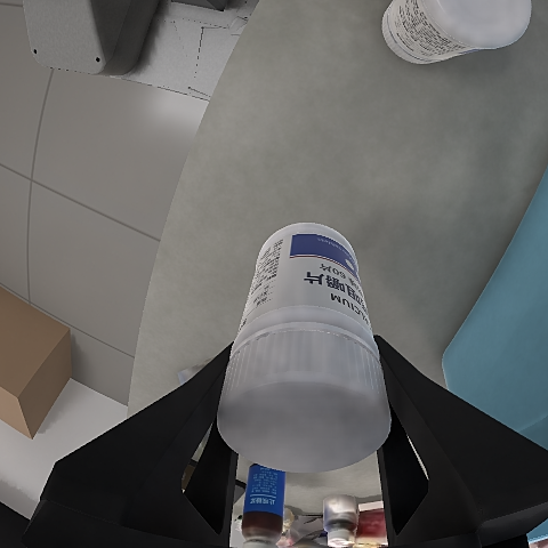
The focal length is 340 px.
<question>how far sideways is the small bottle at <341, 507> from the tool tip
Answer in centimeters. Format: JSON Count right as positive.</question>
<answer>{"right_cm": 4.0}</answer>
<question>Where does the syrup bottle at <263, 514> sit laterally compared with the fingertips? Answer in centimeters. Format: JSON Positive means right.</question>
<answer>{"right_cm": -5.4}</answer>
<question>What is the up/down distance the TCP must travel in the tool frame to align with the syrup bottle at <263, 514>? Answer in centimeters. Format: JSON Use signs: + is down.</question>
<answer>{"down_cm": 29.2}</answer>
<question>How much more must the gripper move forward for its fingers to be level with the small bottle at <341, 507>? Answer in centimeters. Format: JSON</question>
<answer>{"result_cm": 9.2}</answer>
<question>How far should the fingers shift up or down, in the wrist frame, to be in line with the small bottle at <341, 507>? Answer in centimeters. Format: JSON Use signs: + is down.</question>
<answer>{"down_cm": 39.8}</answer>
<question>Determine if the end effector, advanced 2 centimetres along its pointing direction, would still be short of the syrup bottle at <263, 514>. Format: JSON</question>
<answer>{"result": true}</answer>
